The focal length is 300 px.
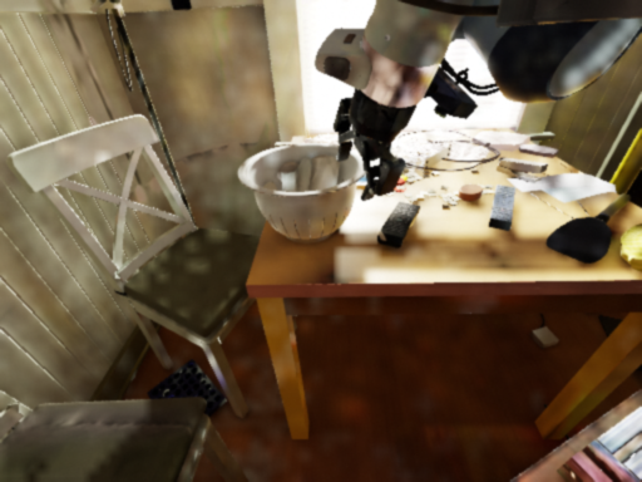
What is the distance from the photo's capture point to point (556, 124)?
4.203 ft

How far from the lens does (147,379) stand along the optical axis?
3.987 feet

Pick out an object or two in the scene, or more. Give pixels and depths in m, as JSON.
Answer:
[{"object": "paper sheet", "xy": [591, 191], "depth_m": 0.772}, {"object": "white chair", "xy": [207, 294], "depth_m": 0.888}, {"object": "white paper sheets", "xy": [563, 178], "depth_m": 0.829}, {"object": "black remote control", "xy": [394, 231], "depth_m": 0.636}, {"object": "white colander", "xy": [321, 205], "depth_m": 0.558}, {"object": "spatula", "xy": [583, 244], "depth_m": 0.593}]

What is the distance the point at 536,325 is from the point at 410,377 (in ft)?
2.121

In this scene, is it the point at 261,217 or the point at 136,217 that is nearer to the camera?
the point at 136,217

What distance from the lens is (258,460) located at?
3.191 ft

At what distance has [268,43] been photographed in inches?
43.77

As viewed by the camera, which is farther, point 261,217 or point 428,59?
point 261,217

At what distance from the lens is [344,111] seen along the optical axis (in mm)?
439

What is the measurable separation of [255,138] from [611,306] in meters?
1.294

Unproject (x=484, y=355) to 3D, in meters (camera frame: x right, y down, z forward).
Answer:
(0.671, 0.470, 1.228)

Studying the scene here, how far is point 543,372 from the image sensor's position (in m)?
1.162

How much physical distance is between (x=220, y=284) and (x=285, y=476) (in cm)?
63.3

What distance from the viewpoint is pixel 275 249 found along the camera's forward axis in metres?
0.652

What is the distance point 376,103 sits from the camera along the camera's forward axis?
1.122 ft

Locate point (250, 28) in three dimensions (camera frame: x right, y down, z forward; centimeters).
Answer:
(-26.1, -78.4, 110.5)

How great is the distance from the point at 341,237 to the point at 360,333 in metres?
0.803

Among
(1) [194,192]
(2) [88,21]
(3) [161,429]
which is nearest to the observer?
(3) [161,429]
